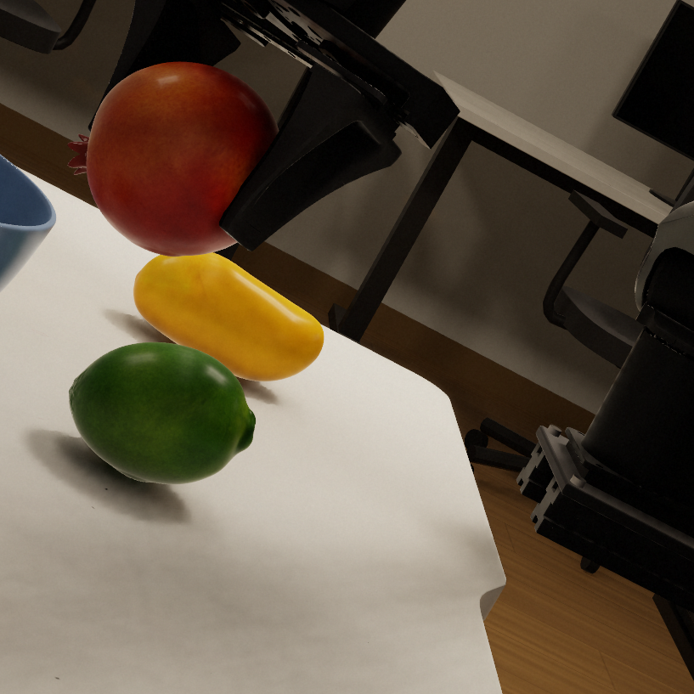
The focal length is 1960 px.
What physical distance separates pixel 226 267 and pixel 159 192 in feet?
1.48

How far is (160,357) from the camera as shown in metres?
0.92

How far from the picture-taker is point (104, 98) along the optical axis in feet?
2.54

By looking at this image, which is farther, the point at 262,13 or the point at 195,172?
the point at 262,13

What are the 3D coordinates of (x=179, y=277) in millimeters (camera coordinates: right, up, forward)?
(-102, 42, 1188)

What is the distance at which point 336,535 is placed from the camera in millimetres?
1026

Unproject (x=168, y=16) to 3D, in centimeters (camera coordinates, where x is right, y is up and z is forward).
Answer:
(-7.3, 13.4, 79.2)

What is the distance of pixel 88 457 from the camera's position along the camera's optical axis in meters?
0.94

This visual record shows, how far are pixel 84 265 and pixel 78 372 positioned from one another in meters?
0.23

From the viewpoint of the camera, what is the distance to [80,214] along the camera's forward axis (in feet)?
4.63

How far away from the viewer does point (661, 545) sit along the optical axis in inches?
46.50

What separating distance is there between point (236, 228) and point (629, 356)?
19.73 inches

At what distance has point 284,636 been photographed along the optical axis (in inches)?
33.68

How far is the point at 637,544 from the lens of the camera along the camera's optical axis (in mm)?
1181

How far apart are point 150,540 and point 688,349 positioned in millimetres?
423

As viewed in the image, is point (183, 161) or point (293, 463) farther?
point (293, 463)

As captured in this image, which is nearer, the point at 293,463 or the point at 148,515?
the point at 148,515
